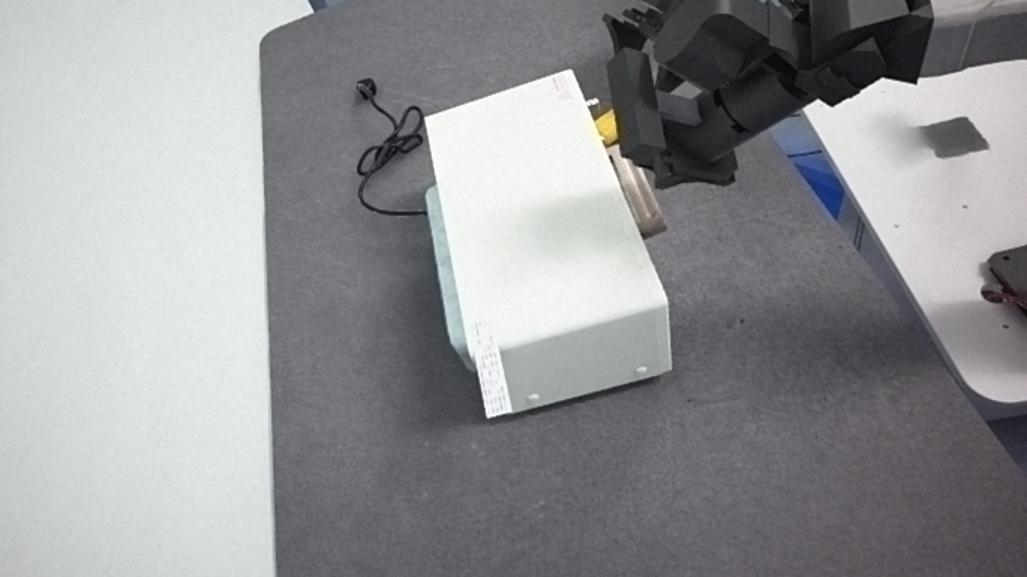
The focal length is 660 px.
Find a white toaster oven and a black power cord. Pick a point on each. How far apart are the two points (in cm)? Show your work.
White toaster oven: at (567, 321), depth ≈ 64.9 cm
Black power cord: at (366, 84), depth ≈ 122.8 cm
Offset in the image plane ≈ 45.2 cm
Depth offset = 122.8 - 64.9 = 57.9 cm
Total distance = √(offset in the image plane² + depth offset²) = √(45.2² + 57.9²) = 73.5 cm
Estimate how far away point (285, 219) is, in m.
1.130
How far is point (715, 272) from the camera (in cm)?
85.0
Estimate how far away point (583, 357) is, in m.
0.700
